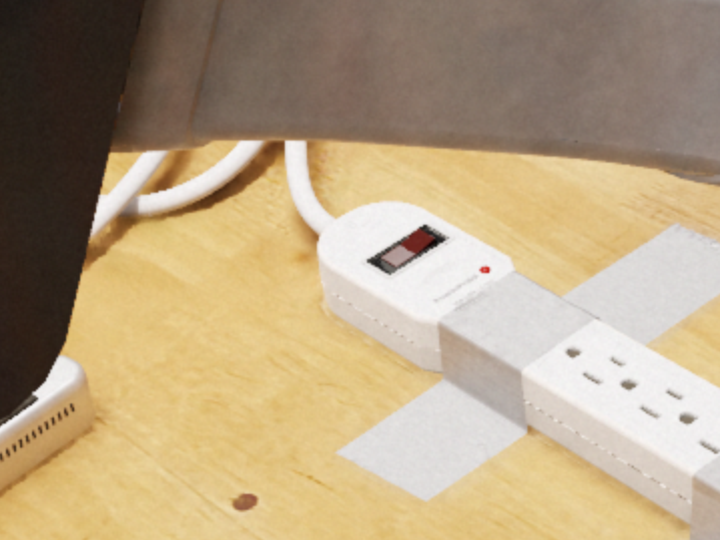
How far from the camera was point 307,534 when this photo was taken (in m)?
0.834

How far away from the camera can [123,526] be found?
0.849 m

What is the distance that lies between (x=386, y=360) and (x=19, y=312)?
0.445 meters

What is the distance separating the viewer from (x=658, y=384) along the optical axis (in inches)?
32.84

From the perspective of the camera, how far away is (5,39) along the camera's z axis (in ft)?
1.432

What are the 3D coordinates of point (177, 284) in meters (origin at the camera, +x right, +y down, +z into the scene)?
(-0.076, 0.006, 0.966)

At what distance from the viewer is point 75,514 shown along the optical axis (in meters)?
0.858

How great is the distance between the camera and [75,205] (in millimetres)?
462

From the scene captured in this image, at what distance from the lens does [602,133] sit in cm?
52.3

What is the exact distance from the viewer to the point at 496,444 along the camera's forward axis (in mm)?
861

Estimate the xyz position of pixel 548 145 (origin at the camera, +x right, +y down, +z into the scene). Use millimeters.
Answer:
(42, -28, 521)

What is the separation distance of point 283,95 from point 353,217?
452 mm

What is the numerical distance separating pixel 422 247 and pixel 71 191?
46.3cm

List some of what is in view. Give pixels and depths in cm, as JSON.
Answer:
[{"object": "white power cord", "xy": [195, 191], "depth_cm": 100.1}]
